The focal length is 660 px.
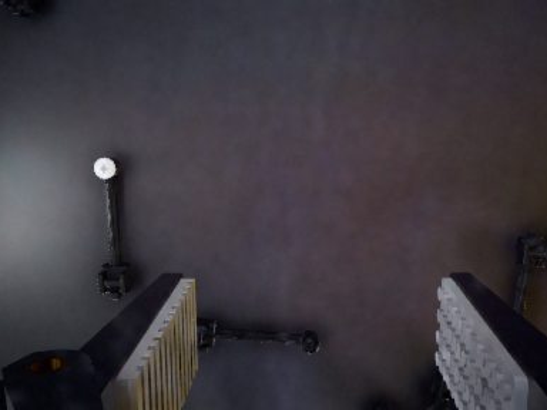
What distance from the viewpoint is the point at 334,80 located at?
227 millimetres

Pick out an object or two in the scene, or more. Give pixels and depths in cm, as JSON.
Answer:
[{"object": "slender black rod", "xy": [114, 279], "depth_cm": 23.3}]

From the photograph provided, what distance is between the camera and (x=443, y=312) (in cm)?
14.6

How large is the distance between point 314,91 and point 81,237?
0.10 meters

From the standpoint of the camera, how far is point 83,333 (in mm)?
247

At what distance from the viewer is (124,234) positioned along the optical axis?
0.785ft

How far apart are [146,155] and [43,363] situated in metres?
0.15

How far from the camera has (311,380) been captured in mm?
247

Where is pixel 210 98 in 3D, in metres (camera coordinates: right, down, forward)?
(-0.022, -0.037, 0.229)

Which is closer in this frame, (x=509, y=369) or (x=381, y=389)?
(x=509, y=369)

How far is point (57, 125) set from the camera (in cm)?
23.3

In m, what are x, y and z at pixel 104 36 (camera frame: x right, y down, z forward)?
(-0.057, -0.057, 0.226)

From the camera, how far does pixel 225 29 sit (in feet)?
0.74

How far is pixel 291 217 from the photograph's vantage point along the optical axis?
0.24 metres

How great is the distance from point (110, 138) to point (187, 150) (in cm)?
2.7

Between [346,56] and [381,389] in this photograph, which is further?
[381,389]

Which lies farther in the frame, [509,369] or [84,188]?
[84,188]

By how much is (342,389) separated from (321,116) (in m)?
0.10
